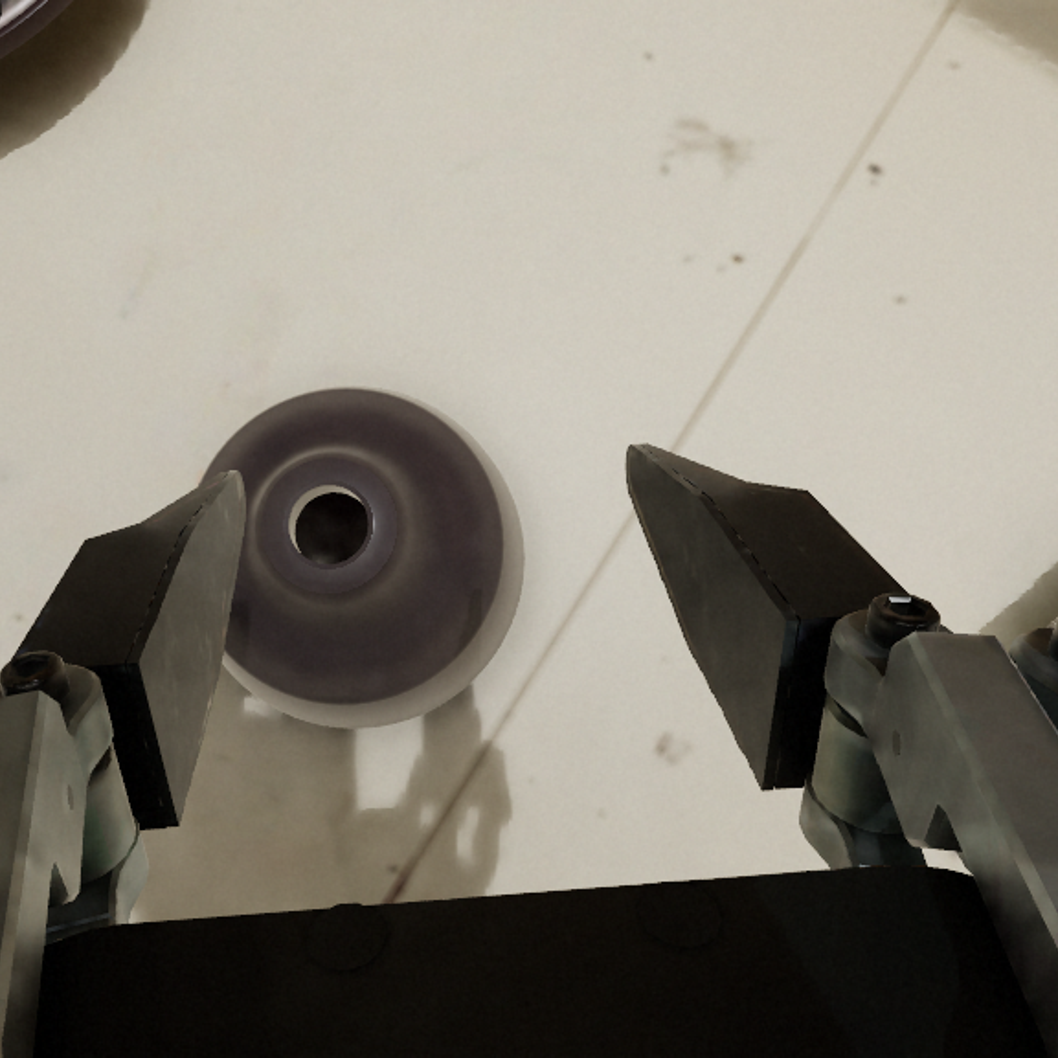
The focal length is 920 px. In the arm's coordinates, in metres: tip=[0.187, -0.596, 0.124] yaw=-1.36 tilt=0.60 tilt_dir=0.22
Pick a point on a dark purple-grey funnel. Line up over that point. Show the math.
Dark purple-grey funnel: pixel (283, 647)
Going straight down, the gripper lands at: (431, 539)
Offset right in the image ≈ -0.040 m
Offset up in the image ≈ -0.025 m
Image right, in the arm's axes = (cos(yaw), sin(yaw)) = (cos(-1.36), sin(-1.36)) = (0.209, -0.978)
Image up, in the arm's axes = (-sin(yaw), cos(yaw)) = (0.978, 0.209)
Move = offset right * image right + offset up * image up = -0.040 * (0.209, -0.978) + (-0.025) * (0.978, 0.209) = (-0.033, 0.034) m
New position = tip + move = (0.187, -0.596) + (-0.033, 0.034) = (0.154, -0.562) m
Distance to move = sqrt((-0.033)^2 + 0.034^2) = 0.047 m
Already lined up (within 0.02 m)? 0.047 >= 0.02, so no
